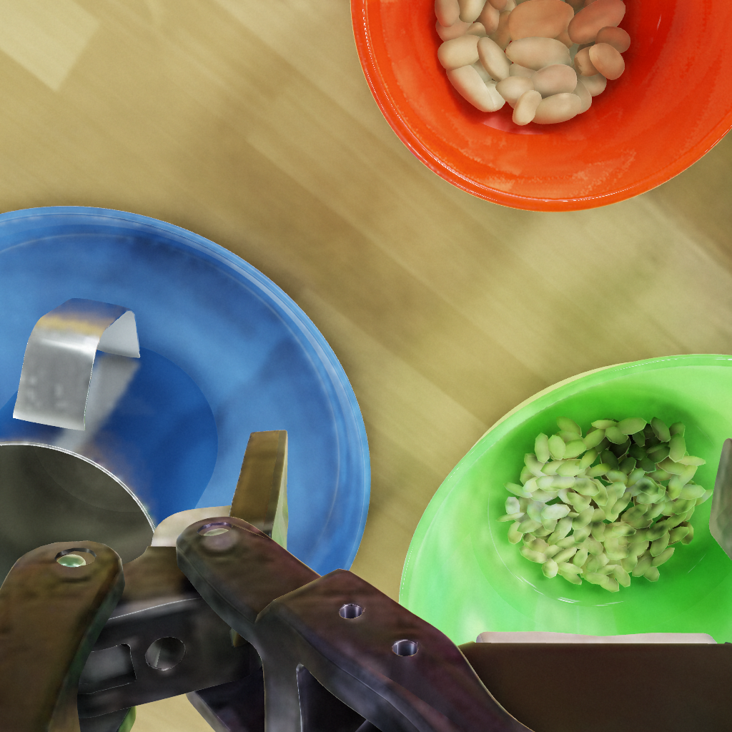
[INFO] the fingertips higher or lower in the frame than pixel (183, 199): lower
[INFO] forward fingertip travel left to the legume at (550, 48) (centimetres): 10.0
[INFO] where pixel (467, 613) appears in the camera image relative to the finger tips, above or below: below
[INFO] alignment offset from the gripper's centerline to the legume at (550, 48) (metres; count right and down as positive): 0.029, -0.084
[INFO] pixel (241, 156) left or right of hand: left
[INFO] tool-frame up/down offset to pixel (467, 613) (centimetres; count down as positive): 10.4
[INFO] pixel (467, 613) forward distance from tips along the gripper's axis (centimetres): 8.1
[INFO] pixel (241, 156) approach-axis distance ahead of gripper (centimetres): 11.2
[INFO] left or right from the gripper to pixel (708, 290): right
